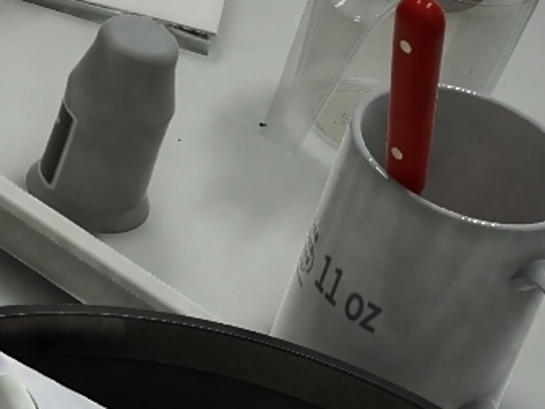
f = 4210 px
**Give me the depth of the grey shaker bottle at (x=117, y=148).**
Roughly 146 cm.

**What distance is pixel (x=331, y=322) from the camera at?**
I'd say 141 cm.

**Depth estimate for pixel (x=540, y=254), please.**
Estimated at 139 cm.

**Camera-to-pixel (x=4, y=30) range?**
Looks like 157 cm.

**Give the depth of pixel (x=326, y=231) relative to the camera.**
It's 141 cm away.

